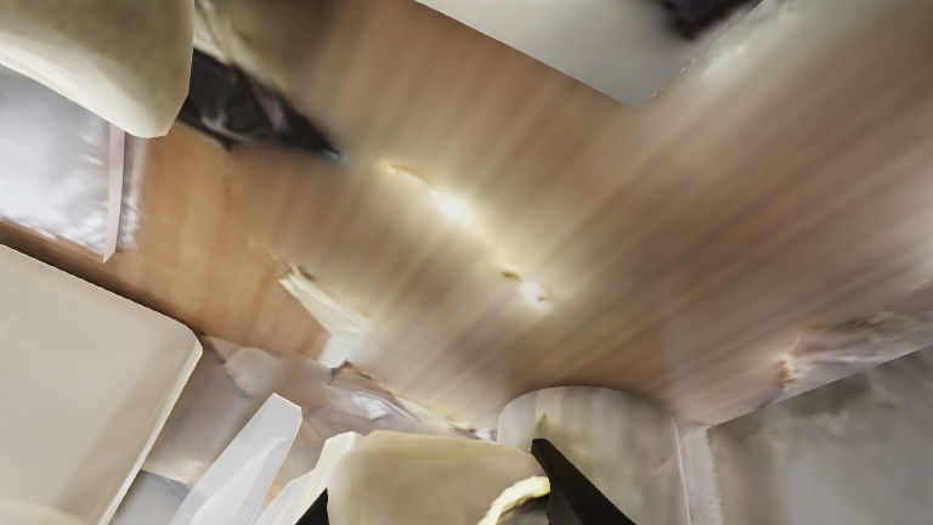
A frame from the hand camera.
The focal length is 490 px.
[request] how far is the translucent strip at column 246, row 458 off the gripper centerline, left or right? Answer in meters. Number only. Use signs: + is right.
[reply] -0.064
